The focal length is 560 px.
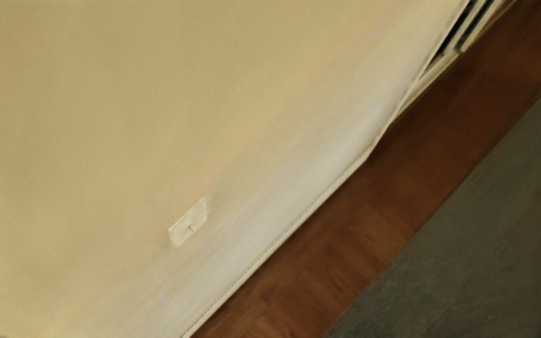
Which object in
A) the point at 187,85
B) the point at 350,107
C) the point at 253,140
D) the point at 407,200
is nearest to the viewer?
the point at 187,85

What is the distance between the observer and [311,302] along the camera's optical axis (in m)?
2.282

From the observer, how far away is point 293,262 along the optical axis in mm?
2337

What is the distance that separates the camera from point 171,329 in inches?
68.69

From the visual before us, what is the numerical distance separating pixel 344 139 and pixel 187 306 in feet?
2.246

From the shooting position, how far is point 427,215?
8.101ft

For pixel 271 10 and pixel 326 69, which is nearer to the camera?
pixel 271 10

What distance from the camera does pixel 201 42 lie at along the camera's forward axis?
542mm

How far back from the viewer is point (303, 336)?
2.229 meters

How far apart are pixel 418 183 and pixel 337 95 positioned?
145.3cm

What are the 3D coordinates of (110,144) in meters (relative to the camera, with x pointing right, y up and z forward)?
(-0.156, 0.023, 0.547)

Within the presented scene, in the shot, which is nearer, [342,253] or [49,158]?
[49,158]

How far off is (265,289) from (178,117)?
1747mm

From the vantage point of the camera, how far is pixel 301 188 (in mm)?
1748

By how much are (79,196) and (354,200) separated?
6.483ft

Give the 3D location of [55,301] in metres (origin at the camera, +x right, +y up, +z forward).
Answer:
(-0.285, -0.175, 0.744)

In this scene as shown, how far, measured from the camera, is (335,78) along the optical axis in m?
1.062

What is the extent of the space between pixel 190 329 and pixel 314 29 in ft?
5.134

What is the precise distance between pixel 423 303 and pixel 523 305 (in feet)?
1.418

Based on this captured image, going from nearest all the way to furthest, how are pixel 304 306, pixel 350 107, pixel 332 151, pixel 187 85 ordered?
pixel 187 85 < pixel 350 107 < pixel 332 151 < pixel 304 306

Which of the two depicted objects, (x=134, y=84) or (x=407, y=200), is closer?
(x=134, y=84)

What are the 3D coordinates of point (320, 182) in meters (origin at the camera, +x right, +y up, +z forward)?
(0.179, -0.047, 1.998)

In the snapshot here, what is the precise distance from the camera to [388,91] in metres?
1.708
